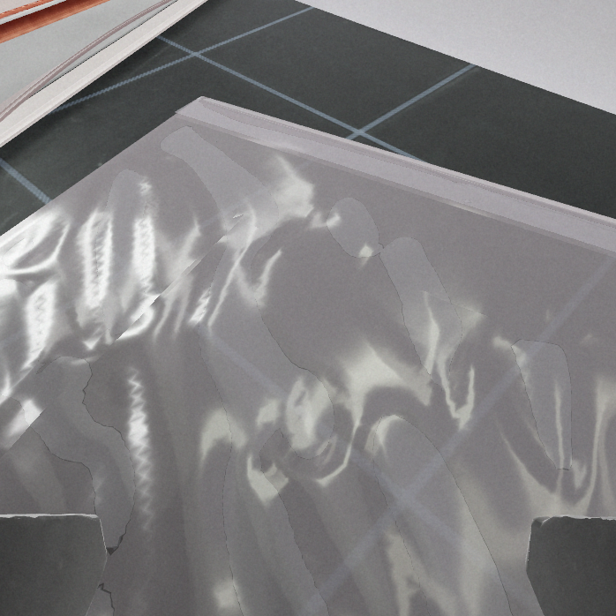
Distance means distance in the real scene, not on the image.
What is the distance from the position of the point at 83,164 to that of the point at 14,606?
0.169 meters

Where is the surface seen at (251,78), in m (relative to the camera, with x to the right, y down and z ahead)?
(-0.026, -0.105, 0.250)

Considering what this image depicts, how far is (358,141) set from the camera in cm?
21.4

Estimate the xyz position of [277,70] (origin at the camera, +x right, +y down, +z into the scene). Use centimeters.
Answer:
(-1.4, -11.2, 25.6)

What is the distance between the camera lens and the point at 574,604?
0.275ft

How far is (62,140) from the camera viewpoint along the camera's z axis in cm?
21.5

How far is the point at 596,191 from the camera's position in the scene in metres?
0.192

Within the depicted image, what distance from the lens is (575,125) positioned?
0.729 ft

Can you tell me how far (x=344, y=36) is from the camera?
0.281 m

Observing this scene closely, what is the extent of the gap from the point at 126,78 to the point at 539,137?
183mm

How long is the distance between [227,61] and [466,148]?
126 mm

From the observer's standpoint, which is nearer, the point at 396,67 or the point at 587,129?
the point at 587,129

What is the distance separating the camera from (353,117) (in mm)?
226

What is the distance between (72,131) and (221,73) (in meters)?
0.075

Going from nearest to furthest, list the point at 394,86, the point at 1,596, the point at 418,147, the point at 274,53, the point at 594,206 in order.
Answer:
the point at 1,596, the point at 594,206, the point at 418,147, the point at 394,86, the point at 274,53

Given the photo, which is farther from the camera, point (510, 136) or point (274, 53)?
point (274, 53)

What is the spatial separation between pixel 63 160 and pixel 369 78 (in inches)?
5.46

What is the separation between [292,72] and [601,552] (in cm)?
23.4

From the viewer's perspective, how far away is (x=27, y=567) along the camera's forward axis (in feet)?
0.244

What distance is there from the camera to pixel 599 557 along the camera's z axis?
3.04 inches

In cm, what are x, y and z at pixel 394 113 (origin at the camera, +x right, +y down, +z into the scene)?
(3.6, -8.2, 22.9)

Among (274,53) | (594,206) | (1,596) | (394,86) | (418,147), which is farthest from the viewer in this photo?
(274,53)

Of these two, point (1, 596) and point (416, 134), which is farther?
point (416, 134)
